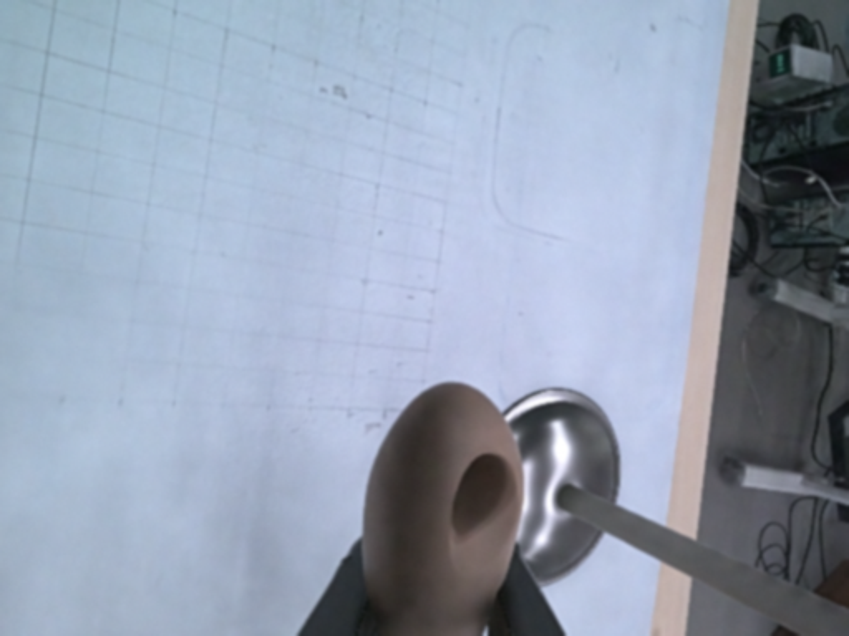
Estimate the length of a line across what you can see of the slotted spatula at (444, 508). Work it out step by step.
Physical size ≈ 1.9 cm
Endpoints: (363, 508), (521, 508)
Size in pixels = 521 - 363 = 158 px
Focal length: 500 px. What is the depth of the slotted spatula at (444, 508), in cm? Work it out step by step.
Distance from the camera = focal length × physical size / size in pixels = 500 × 1.9 / 158 = 6.0 cm
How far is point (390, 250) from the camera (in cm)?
31.2
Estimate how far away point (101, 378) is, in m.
0.24
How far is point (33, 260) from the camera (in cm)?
23.0
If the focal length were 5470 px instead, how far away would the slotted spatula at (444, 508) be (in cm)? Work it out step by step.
Distance from the camera = focal length × physical size / size in pixels = 5470 × 1.9 / 158 = 65.8 cm
